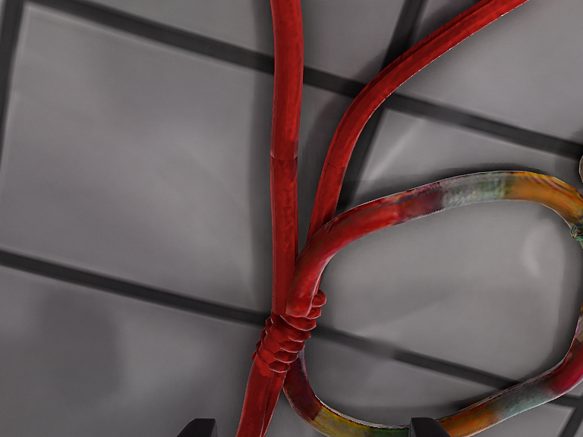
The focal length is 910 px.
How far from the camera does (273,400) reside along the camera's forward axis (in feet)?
0.442

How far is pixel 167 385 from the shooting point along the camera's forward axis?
0.454 ft

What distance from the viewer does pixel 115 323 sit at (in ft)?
0.437

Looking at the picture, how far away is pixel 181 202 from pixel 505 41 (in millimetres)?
48

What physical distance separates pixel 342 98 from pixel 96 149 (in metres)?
0.033

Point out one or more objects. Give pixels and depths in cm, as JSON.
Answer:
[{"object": "red cord", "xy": [288, 83], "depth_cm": 10.9}]

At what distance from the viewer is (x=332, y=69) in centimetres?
11.3

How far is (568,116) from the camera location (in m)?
0.117

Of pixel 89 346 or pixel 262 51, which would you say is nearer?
pixel 262 51

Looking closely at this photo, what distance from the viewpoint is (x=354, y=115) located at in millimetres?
112

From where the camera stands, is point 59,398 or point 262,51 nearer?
point 262,51

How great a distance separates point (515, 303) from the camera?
130 mm

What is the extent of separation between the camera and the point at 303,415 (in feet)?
0.446

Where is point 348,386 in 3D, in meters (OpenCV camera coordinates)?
(0.009, 0.026, 0.140)

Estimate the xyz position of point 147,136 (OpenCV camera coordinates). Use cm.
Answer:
(-1.9, -1.1, 11.9)

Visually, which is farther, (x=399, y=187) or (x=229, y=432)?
(x=229, y=432)

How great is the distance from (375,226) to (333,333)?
2.5cm

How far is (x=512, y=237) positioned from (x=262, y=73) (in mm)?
42
